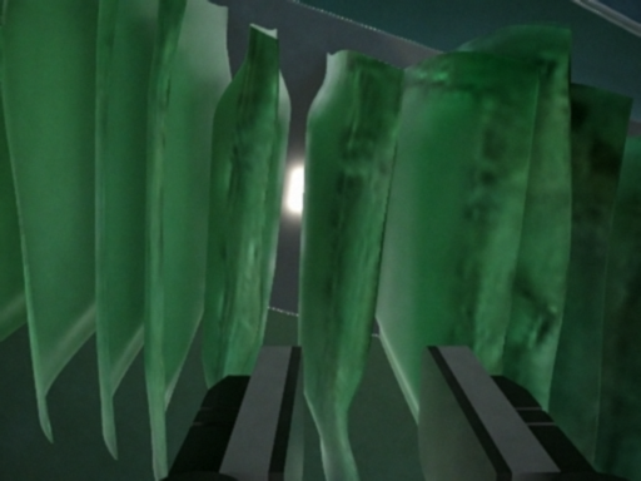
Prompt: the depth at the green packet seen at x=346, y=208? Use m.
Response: 0.090 meters

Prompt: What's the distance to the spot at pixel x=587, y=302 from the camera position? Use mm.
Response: 91 millimeters

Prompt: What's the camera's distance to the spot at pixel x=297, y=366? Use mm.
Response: 81 millimeters

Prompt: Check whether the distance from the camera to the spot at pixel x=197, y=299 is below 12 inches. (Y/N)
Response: Y

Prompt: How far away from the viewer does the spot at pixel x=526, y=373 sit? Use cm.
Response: 9.9 centimeters

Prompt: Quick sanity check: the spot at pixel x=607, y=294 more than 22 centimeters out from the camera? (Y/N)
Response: N

